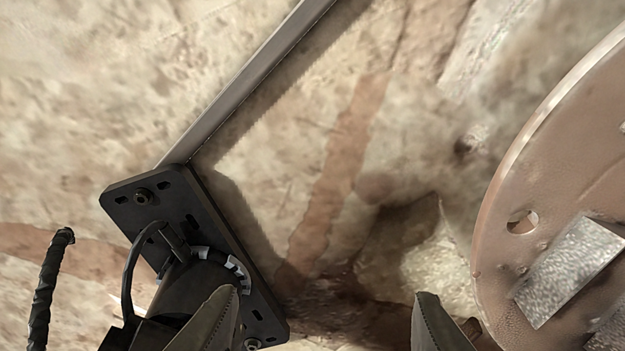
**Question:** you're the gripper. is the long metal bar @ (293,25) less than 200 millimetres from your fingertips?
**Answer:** Yes.

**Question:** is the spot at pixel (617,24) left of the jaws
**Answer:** No.

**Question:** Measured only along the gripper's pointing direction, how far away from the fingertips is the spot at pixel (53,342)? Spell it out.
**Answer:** One hundred fifty-four millimetres.

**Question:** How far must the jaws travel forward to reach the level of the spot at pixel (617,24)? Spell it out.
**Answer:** One hundred eighty-six millimetres.

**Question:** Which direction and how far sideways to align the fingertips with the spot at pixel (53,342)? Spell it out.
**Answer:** Left: two hundred eighty-two millimetres.

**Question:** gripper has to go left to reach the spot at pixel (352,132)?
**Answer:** No.

